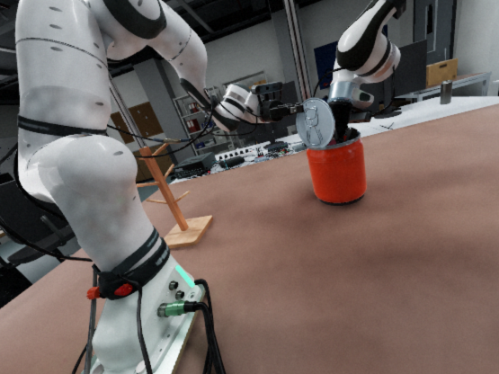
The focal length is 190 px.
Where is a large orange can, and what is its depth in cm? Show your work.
Pixel: (341, 171)
Edges: (319, 98), (349, 204)
Span in the image = √((349 - 319)² + (204 - 98)²) = 110 px
Actual span ≈ 33.8 cm
Depth = focal length · actual span / span in the image = 190 · 33.8 / 110 = 58.4 cm
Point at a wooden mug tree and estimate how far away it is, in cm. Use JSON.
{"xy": [194, 227], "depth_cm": 72.1}
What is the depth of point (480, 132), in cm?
83.2
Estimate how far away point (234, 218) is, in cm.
73.6
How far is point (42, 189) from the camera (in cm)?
27.2
